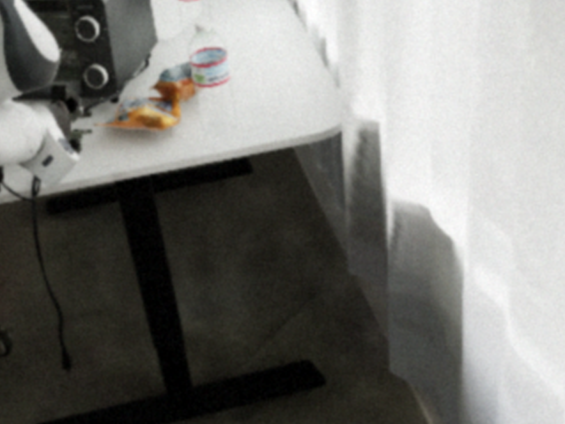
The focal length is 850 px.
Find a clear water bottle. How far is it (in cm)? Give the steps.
Pixel: (209, 91)
Edges: (204, 32), (221, 136)
Size in pixels = sqrt((221 - 204)^2 + (136 - 32)^2) = 105 px
True size: about 17.9 cm
Depth = focal length * true size / size in pixels = 850 * 17.9 / 105 = 144.9 cm
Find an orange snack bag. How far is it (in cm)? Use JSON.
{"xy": [142, 114], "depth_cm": 145.4}
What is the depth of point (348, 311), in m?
2.119
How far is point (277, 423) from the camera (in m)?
1.878
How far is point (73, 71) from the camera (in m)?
1.680
